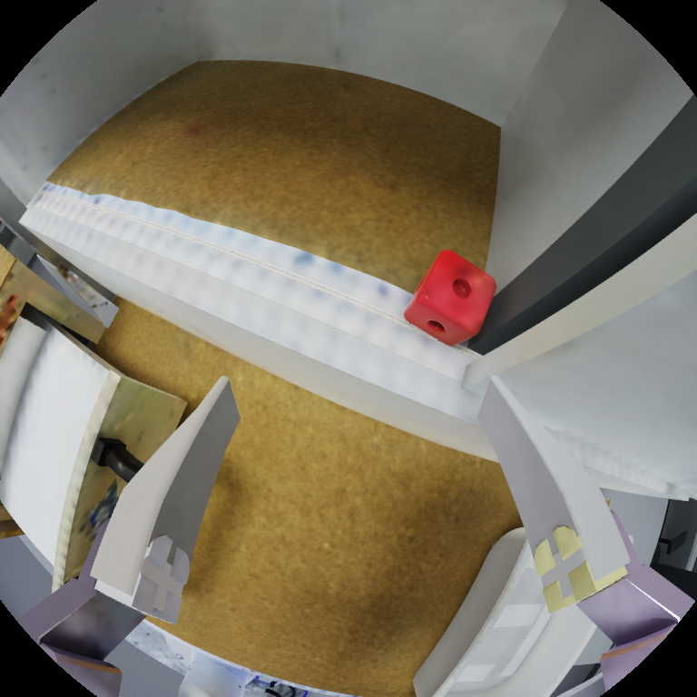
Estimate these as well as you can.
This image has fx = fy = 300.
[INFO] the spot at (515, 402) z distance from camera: 2.9in.
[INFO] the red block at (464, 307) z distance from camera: 5.3in.
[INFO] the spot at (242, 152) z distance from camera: 7.8in.
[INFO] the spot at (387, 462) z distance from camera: 14.6in.
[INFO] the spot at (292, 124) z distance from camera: 8.5in.
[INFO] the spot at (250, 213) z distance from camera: 7.0in.
